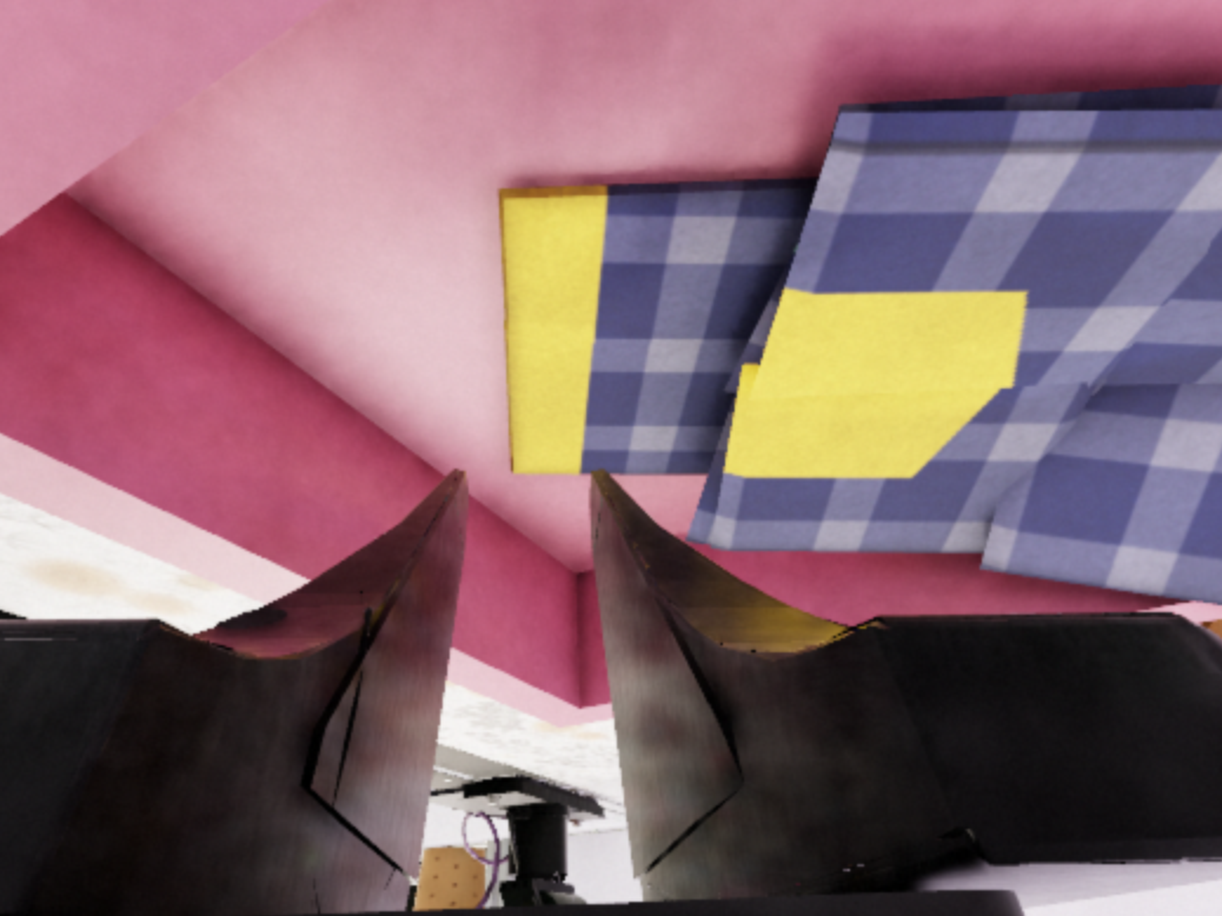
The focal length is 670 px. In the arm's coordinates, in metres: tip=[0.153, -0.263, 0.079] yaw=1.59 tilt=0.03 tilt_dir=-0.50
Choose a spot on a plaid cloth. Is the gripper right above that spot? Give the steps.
Plaid cloth: at (1126, 354)
Where the gripper would land: (530, 310)
Offset right in the picture ≈ 0.147 m
Offset up in the picture ≈ 0.005 m, ignoring height (the point only appears below the landing spot because of the viewpoint)
Picture right, in the arm's axes = (cos(yaw), sin(yaw)) = (cos(1.59), sin(1.59)) = (-0.019, 1.000)
Picture up, in the arm's axes = (-sin(yaw), cos(yaw)) = (-1.000, -0.019)
Move = offset right * picture right + offset up * picture up = 0.147 * (-0.019, 1.000) + 0.005 * (-1.000, -0.019) = (-0.008, 0.147) m
New position = tip + move = (0.153, -0.263) + (-0.008, 0.147) = (0.145, -0.116) m
Distance to move = sqrt((-0.008)^2 + 0.147^2) = 0.147 m
Lined up (within 0.02 m)? 0.147 >= 0.02, so no
